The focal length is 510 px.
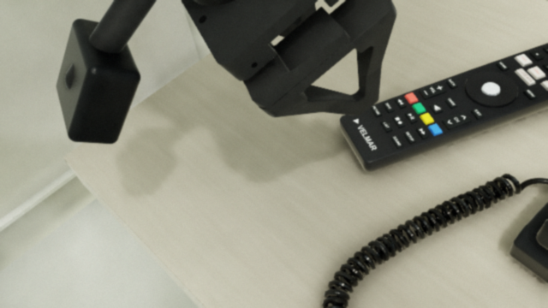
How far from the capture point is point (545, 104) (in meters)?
0.344

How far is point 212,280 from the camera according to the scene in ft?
1.011

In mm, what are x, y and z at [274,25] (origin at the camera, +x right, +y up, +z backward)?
(0, 47, -186)

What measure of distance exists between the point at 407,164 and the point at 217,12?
0.622 feet

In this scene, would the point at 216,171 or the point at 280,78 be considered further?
the point at 216,171

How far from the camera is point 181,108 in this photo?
40.2cm

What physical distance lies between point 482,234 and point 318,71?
0.169 meters

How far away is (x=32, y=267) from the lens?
75.7cm

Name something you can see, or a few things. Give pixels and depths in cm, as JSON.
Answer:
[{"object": "black tv remote", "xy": [477, 101], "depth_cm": 34.3}]

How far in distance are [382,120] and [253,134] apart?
0.311 ft

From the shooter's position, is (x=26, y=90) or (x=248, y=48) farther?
(x=26, y=90)

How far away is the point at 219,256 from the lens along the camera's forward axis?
0.317m

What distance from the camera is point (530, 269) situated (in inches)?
11.13

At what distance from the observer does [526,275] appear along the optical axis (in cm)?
28.7

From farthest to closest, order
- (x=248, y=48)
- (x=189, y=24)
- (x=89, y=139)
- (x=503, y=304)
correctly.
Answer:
(x=189, y=24) > (x=503, y=304) > (x=89, y=139) > (x=248, y=48)

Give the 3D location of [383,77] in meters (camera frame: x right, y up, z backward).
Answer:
(0.085, 0.060, -0.396)

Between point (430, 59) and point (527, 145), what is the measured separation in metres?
0.103

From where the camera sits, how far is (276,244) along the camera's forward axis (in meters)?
0.318
